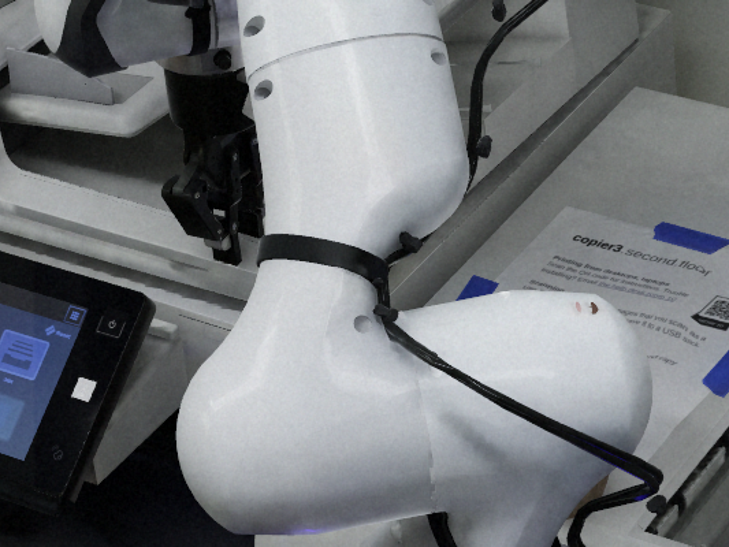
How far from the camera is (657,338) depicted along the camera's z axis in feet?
8.402

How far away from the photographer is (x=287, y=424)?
1.794 m

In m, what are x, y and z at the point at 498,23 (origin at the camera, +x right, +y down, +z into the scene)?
(0.109, -0.203, 2.812)

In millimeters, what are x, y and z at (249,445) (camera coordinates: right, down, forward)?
(-60, 89, 1795)

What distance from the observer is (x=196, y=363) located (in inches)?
104.44

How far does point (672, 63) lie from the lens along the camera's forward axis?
2933mm

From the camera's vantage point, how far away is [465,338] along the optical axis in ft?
5.949

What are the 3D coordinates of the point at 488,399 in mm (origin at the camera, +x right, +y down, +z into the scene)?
(63, 64, 1757)

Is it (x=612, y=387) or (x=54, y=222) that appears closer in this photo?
(x=612, y=387)

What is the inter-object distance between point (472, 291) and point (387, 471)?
84.0 centimetres

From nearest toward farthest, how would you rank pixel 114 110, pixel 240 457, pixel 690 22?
pixel 240 457
pixel 114 110
pixel 690 22

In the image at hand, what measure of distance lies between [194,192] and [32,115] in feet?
0.793

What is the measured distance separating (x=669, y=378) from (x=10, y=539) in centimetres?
56.0

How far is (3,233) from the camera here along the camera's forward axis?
2737mm

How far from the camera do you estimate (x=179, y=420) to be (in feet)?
6.009

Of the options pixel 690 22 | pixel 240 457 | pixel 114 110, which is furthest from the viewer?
pixel 690 22

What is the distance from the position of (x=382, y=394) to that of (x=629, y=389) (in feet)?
0.434

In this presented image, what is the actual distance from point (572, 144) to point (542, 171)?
0.158 feet

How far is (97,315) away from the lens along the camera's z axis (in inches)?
101.74

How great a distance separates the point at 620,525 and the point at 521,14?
0.538 m

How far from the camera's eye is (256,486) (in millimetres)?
1800

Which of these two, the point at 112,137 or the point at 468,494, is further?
the point at 112,137
